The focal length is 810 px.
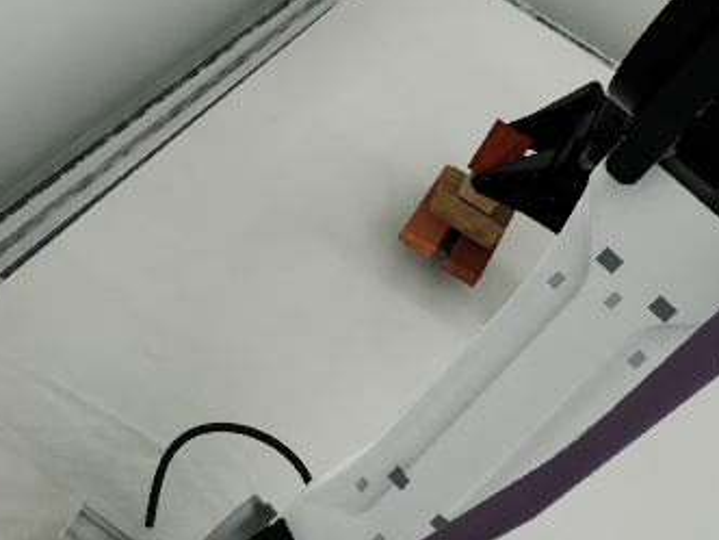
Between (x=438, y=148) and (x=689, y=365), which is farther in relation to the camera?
(x=438, y=148)

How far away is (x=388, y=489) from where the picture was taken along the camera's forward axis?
0.285 m

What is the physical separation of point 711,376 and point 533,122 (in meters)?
0.479

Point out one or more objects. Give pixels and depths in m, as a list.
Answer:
- red orange triangular block (516,144): 0.559 m
- orange brown wood block (419,233): 0.617 m
- long red brown wood block (460,263): 0.614 m

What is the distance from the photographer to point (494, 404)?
0.860 ft

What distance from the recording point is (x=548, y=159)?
505mm

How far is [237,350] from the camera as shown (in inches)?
22.33

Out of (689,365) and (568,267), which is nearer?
(689,365)

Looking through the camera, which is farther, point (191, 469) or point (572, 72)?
point (572, 72)

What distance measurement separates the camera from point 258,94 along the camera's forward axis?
70.8 centimetres

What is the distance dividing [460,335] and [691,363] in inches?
19.90

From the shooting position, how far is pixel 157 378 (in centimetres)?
53.8

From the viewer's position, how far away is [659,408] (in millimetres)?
133

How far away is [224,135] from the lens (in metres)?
0.669

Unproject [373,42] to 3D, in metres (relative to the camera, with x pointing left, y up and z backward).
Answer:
(-0.014, 0.228, -0.798)

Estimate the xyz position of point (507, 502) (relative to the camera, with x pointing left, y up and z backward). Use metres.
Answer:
(-0.027, -0.041, -0.149)

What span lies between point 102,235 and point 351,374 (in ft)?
0.663

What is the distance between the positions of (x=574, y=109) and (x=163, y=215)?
1.015ft
